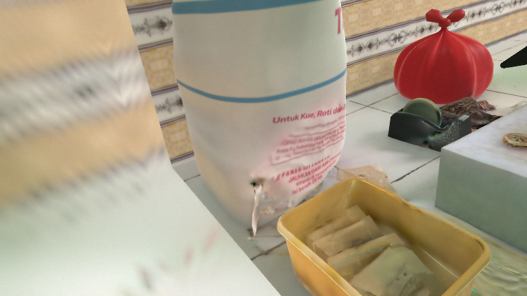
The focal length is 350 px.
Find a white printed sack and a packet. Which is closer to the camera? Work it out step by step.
White printed sack: pixel (295, 122), depth ~ 54.6 cm
Packet: pixel (367, 279), depth ~ 43.1 cm
Depths: 43.1 < 54.6
Closer to the camera: packet
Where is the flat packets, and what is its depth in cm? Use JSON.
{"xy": [347, 215], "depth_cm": 51.3}
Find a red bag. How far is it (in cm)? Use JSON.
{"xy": [446, 66], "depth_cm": 91.7}
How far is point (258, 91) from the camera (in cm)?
49.6
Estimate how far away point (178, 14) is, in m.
0.548
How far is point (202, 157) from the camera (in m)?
0.682
